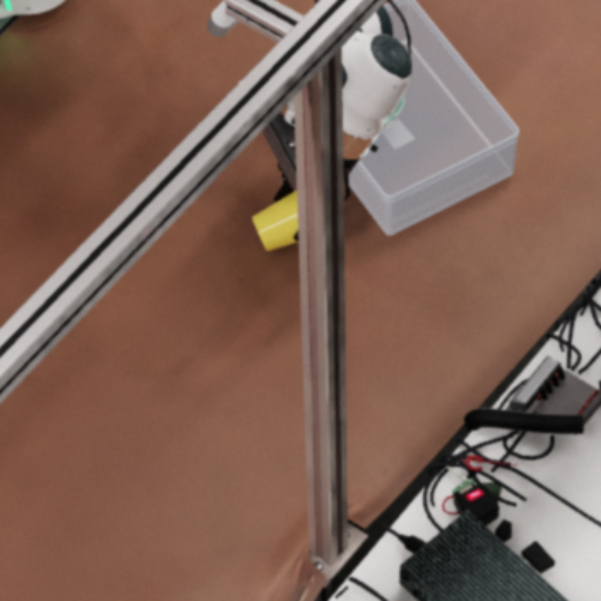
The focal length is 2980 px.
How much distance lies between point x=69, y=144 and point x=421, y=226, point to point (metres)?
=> About 0.55 metres
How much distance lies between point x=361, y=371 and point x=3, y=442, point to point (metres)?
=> About 0.52 metres
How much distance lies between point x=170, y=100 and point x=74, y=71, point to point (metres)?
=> About 0.16 metres
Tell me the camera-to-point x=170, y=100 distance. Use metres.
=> About 4.57 metres
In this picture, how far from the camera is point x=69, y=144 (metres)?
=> About 4.53 metres
